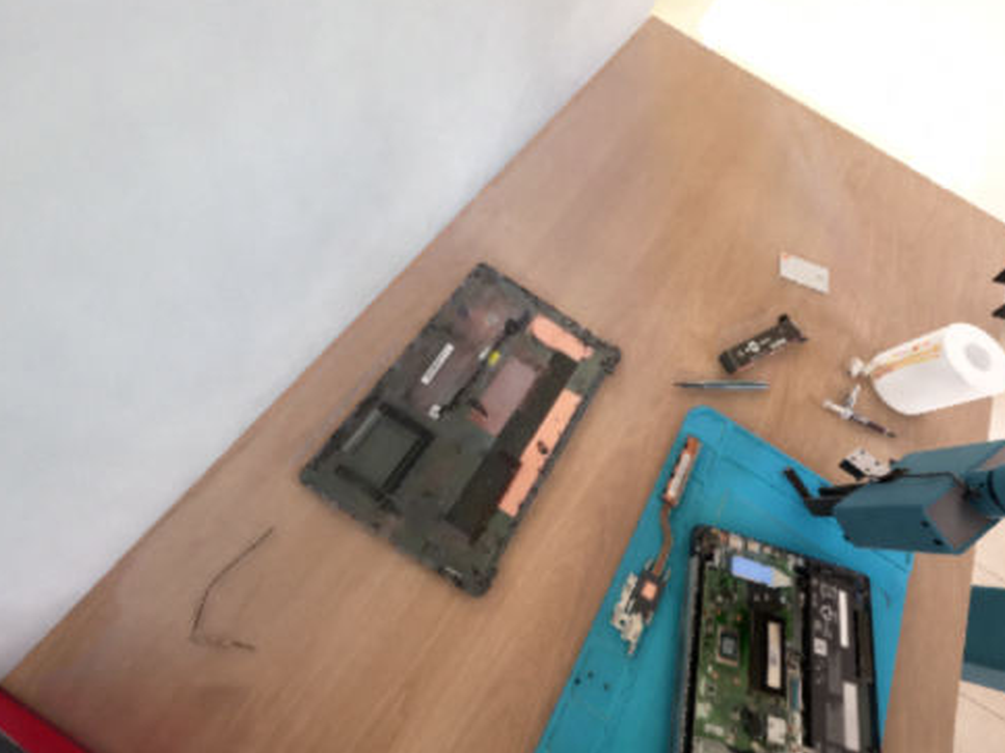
* **the grey laptop bottom cover at (466, 478) real width:** 23.2 centimetres
* **true length of the grey laptop bottom cover at (466, 478):** 36.0 centimetres
* **camera-to-blue work mat at (621, 718) distance:** 39.7 centimetres
* **the laptop heatsink at (650, 581) distance to camera:** 44.1 centimetres
* **the grey laptop bottom cover at (466, 478) z-depth:** 44.6 centimetres
